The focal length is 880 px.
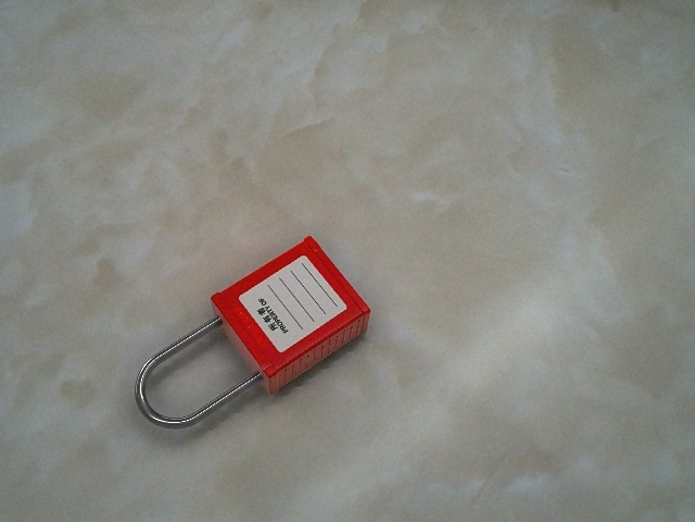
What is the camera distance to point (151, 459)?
309mm

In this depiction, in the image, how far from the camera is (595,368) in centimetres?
33.4

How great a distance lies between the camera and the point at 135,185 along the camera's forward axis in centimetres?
36.1

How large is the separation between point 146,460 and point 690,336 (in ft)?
0.689

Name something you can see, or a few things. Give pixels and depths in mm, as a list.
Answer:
- red padlock (263, 323): 313 mm

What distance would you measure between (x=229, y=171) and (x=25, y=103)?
0.315ft

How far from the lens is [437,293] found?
0.345m

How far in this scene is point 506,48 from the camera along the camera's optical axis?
0.404 metres

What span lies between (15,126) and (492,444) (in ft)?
0.774

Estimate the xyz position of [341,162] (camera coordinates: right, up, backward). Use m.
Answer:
(-0.003, 0.042, -0.371)

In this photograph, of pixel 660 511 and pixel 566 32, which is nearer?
pixel 660 511

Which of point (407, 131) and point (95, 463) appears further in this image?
point (407, 131)

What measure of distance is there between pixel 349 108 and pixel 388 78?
2.4cm

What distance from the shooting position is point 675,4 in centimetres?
42.2

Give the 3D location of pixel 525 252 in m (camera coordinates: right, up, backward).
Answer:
(0.071, 0.003, -0.356)

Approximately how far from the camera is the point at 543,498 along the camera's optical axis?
12.22 inches

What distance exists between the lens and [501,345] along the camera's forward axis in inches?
13.25

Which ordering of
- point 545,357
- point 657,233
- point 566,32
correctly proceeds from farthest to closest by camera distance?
point 566,32 → point 657,233 → point 545,357
